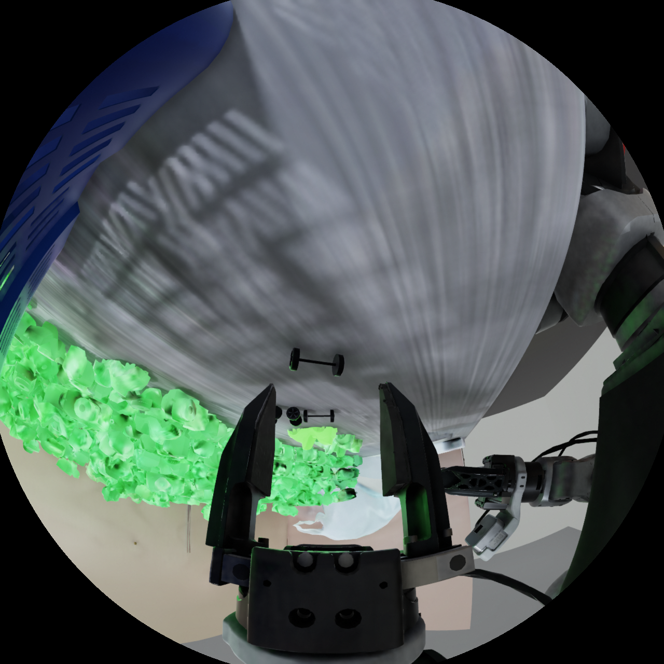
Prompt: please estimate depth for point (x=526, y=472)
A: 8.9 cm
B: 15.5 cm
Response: B

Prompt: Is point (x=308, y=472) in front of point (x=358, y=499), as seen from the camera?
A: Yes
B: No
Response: A

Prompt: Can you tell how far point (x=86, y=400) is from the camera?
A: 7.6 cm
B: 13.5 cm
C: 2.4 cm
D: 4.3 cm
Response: B

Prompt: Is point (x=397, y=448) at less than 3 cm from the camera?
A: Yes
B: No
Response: B

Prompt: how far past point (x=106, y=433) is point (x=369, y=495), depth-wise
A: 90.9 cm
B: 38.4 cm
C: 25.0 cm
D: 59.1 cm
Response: B

